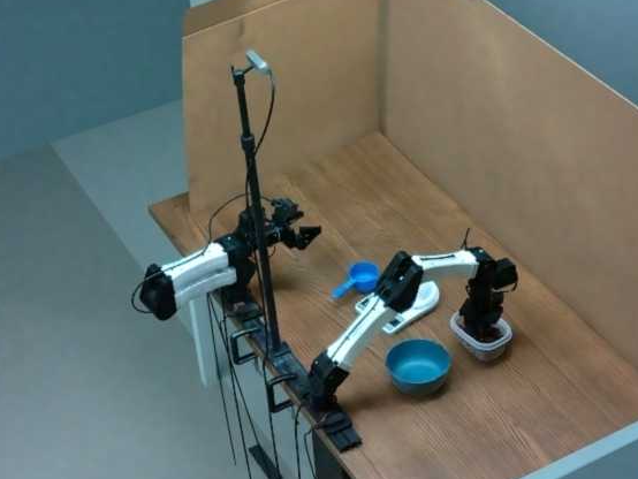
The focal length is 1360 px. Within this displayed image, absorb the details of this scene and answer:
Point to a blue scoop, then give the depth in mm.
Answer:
(357,272), 3887 mm

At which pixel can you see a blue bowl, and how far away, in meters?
(418,369), 3.578 meters

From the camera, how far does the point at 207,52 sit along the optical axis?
3.88 meters

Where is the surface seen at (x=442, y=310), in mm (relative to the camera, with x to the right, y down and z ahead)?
(343, 196, 3763)

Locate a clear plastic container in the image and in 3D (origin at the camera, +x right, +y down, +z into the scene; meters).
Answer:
(460, 319), at (0.378, 0.215, 3.647)

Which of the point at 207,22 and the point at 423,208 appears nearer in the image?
the point at 207,22

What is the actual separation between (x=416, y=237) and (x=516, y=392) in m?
0.70

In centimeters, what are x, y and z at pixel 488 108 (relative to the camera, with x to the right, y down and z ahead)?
(47.2, -36.4, 377.8)

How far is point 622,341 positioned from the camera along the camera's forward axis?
3557 mm

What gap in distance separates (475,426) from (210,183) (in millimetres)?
1237

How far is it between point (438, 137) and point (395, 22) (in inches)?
14.66

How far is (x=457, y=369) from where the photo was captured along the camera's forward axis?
357.5cm

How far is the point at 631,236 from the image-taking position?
334.9 cm

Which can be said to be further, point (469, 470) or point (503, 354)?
point (503, 354)

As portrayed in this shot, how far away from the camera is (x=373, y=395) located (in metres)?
3.52

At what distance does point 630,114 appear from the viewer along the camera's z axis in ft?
10.43

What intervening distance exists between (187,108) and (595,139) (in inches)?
48.84

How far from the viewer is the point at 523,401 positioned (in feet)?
11.38

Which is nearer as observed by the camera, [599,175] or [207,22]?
[599,175]

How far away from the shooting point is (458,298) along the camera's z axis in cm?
379.8
